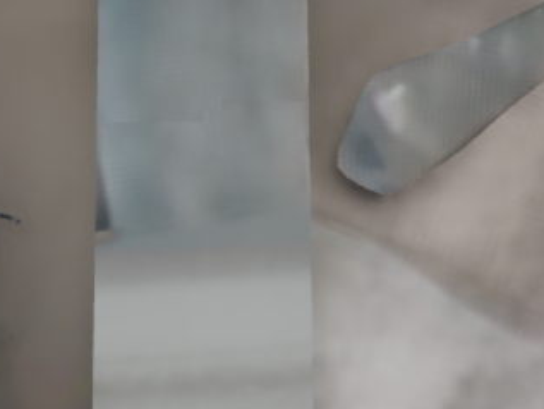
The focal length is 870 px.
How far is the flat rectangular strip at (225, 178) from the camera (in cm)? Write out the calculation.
Physical size: about 5.0 cm
Endpoints: (96, 178), (310, 178)
Size in pixels = 310 - 96 = 214 px
Depth = focal length * physical size / size in pixels = 870 * 5.0 / 214 = 20.3 cm
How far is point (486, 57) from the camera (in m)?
0.205
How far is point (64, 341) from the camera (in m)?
0.199
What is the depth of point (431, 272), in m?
0.200
